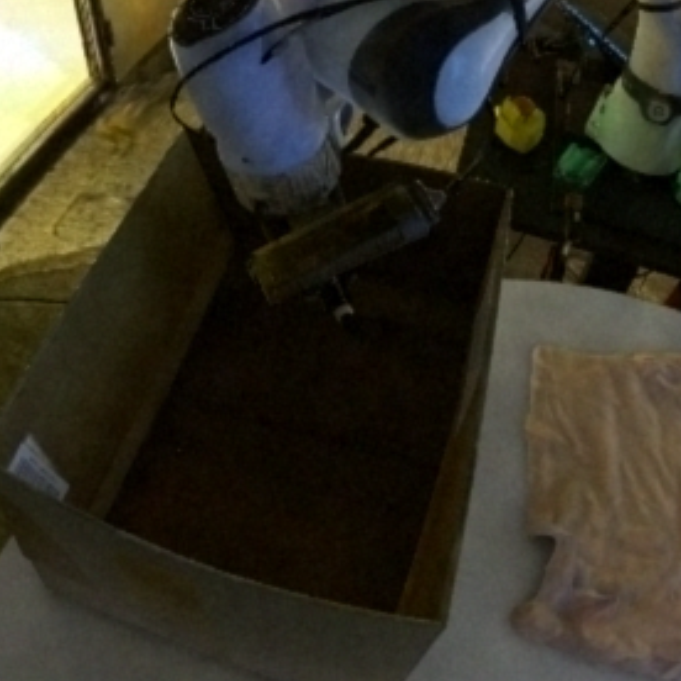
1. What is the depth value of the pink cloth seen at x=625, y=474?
roughly 81.9 cm
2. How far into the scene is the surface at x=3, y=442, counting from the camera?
roughly 51.6 cm
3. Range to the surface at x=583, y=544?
roughly 75.7 cm
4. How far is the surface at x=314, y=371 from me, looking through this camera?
roughly 87.4 cm
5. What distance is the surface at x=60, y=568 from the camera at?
roughly 58.9 cm
